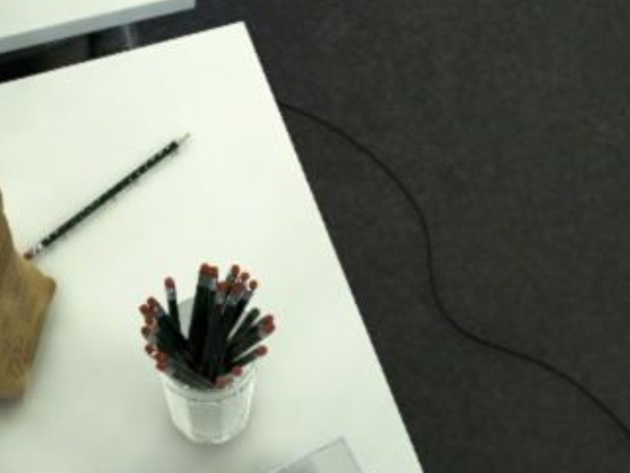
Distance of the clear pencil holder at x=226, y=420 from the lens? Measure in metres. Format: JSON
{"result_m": 1.07}
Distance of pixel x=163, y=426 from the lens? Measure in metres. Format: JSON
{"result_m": 1.13}
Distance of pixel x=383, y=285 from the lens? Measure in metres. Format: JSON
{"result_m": 2.01}
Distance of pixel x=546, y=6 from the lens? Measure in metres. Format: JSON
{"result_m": 2.25}
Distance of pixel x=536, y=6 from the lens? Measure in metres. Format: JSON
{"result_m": 2.25}
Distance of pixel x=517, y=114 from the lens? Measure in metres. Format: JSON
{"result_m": 2.15}
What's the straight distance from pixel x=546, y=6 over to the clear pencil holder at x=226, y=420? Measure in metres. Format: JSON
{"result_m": 1.37}
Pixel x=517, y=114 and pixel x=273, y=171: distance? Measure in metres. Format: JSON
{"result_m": 0.99}
